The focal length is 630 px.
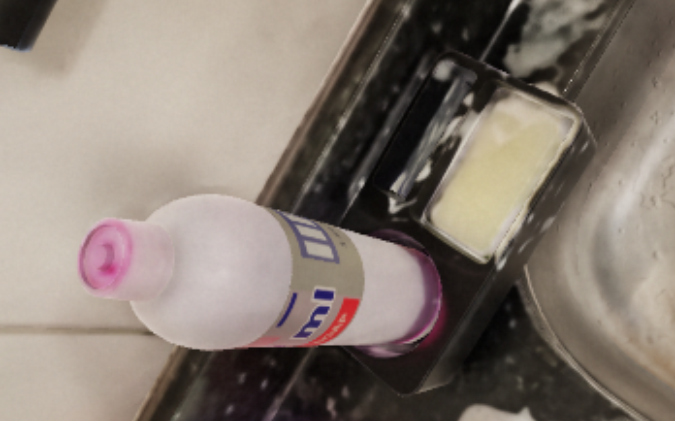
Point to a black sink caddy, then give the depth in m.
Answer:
(441, 354), 0.375 m

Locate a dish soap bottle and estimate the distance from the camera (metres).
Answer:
[222, 245], 0.241 metres

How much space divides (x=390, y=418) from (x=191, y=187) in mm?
222

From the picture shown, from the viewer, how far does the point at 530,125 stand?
0.38m

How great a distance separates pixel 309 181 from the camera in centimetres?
38.6

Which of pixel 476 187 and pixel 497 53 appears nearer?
pixel 476 187

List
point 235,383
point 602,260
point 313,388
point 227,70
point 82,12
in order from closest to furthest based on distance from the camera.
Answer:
1. point 82,12
2. point 227,70
3. point 235,383
4. point 313,388
5. point 602,260

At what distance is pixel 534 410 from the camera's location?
1.304 ft

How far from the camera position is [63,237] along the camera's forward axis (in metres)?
0.32

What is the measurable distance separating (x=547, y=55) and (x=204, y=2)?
24.7 cm

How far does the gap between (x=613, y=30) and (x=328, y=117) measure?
0.21m

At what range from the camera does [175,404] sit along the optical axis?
410 millimetres

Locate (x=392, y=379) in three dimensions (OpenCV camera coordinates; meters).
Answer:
(0.035, 0.105, 0.389)

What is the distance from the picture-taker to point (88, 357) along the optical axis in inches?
14.61

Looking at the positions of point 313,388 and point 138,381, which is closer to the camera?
point 138,381

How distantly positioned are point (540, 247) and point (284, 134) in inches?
8.32

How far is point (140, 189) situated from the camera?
0.34m

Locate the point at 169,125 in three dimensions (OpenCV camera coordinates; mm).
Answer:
(-85, -44, 328)

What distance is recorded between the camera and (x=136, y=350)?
0.40 meters
